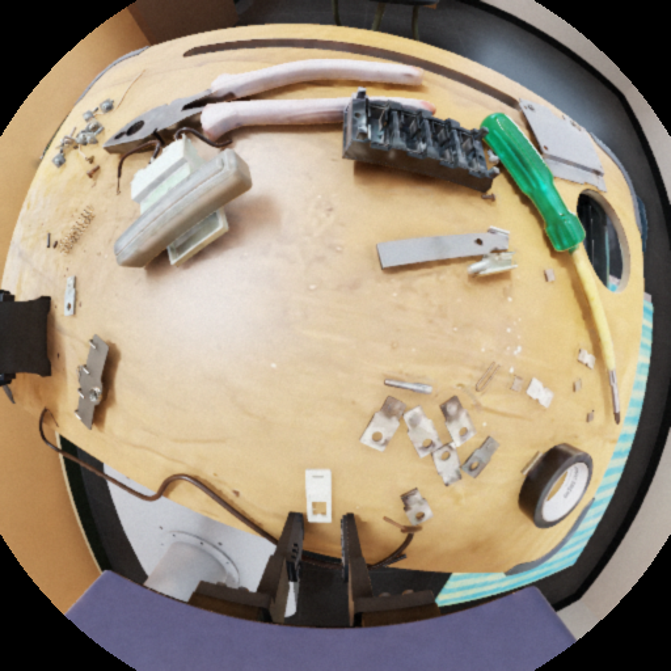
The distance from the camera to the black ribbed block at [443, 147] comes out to 11 cm.
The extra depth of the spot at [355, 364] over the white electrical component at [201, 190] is 3 cm.
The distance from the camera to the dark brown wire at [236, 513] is 11 cm.
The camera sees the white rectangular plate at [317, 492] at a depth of 11 cm.
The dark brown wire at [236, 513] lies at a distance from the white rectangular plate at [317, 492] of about 5 cm.
